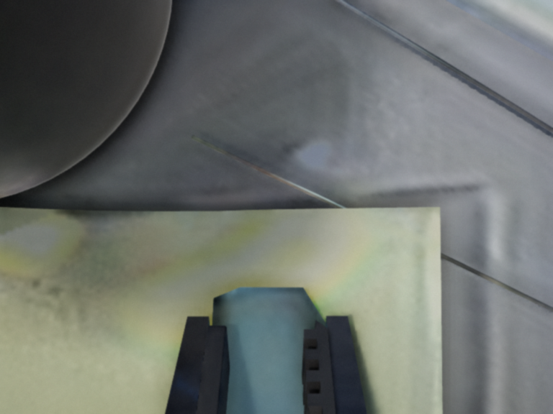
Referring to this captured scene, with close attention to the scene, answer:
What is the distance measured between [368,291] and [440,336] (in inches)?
0.59

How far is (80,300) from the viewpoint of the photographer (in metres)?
0.101

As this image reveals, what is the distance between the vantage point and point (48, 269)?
0.101 meters

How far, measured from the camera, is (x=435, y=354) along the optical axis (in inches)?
3.80

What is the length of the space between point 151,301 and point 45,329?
20 mm

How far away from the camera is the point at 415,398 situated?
3.80 inches

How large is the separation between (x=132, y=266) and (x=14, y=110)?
0.131ft

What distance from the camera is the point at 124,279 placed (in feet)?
0.332

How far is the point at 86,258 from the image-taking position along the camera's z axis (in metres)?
0.102

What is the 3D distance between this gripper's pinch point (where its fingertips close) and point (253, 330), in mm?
4

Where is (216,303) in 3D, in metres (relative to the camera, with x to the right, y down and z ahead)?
(-0.011, 0.017, 0.095)

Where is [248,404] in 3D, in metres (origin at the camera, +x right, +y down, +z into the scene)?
(-0.005, 0.035, 0.095)

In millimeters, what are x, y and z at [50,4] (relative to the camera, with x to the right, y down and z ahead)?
(-26, -23, 62)

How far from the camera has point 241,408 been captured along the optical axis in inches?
3.74

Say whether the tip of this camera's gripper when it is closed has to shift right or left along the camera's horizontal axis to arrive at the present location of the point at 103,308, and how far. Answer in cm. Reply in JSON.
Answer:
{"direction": "left", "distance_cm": 3.1}

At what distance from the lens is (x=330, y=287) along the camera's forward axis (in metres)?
0.099

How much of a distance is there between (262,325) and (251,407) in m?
0.015

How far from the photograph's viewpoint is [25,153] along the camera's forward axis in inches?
3.31

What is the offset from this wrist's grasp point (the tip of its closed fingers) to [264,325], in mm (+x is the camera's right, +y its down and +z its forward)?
(-1, -3, 3)

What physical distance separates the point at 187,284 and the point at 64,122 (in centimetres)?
3.6
